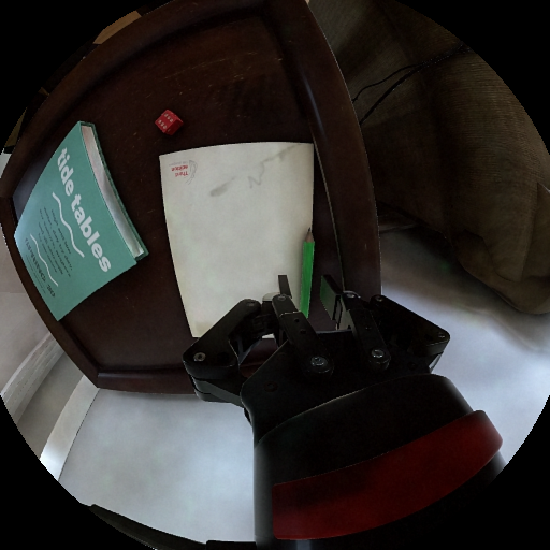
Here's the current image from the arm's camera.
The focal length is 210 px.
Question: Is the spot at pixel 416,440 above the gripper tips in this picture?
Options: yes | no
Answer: no

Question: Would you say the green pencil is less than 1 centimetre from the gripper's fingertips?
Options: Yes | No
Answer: No

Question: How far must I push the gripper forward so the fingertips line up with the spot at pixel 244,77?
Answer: 1 centimetre

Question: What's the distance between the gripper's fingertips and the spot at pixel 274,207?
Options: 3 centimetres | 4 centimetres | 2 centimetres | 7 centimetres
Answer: 7 centimetres

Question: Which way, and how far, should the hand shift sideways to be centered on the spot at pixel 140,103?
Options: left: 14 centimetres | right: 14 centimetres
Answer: left: 14 centimetres

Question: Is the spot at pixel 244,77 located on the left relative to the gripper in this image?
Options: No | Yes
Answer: Yes

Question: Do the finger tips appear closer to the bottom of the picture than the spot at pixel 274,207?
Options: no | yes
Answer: yes

